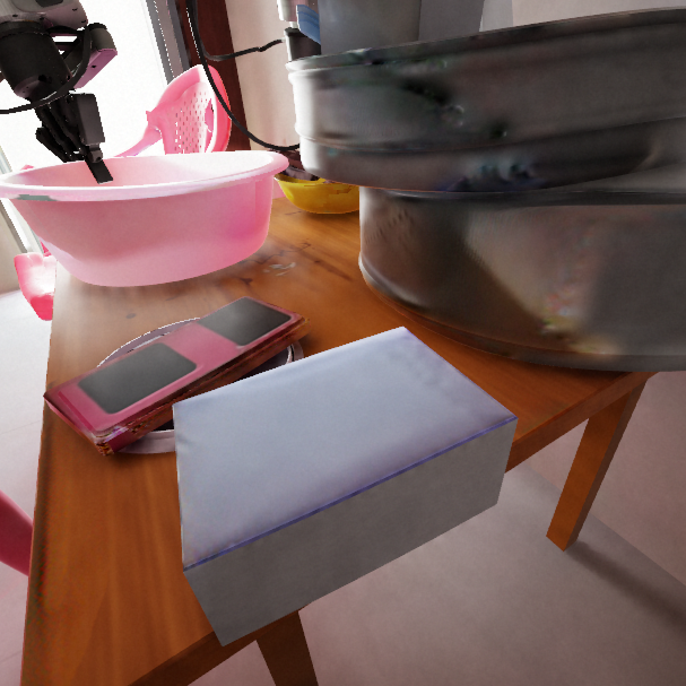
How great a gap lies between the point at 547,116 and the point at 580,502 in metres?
0.60

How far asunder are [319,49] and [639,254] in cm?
50.0

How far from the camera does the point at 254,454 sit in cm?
15.2

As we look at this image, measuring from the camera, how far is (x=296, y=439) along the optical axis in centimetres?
15.7

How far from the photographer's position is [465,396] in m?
0.17

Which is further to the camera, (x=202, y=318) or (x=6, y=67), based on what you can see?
(x=6, y=67)

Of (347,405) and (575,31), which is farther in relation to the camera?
(575,31)

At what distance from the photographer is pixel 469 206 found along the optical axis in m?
0.26

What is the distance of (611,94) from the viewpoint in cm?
22.7

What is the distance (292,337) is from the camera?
0.986 ft

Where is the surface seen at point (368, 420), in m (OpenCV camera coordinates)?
(0.011, 0.032, 0.162)

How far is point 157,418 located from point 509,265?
234mm

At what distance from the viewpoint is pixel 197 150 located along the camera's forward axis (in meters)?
0.97

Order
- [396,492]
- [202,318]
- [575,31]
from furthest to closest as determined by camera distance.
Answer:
[202,318] → [575,31] → [396,492]

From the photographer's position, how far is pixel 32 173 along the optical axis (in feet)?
1.63

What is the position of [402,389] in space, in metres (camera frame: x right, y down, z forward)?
(0.027, 0.021, 0.178)

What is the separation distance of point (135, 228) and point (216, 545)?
35.9 centimetres
